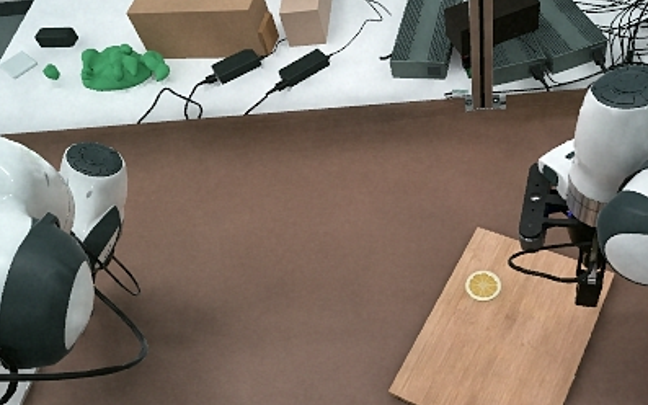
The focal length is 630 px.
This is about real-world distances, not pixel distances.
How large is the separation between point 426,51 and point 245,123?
1.376 ft

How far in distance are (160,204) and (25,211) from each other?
767 mm

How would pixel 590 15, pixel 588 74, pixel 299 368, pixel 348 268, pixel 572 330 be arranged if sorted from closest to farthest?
pixel 572 330
pixel 299 368
pixel 348 268
pixel 588 74
pixel 590 15

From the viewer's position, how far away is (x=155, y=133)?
56.40 inches

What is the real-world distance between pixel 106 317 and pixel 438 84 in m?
0.808

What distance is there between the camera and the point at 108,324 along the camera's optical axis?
3.727ft

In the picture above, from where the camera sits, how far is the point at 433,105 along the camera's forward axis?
1307mm

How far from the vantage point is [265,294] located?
3.616 ft

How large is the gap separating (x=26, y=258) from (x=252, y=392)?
0.602 meters

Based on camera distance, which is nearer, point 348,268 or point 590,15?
point 348,268

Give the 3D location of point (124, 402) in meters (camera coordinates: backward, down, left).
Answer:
(-1.031, 0.324, 0.319)

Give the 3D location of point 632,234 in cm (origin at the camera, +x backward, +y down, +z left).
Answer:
(-52.7, 2.8, -27.2)

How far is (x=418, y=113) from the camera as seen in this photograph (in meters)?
1.301

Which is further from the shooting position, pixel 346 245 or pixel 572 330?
pixel 346 245

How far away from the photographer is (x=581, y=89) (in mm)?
1247

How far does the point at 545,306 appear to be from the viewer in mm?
952

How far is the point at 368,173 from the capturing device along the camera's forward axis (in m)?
1.227
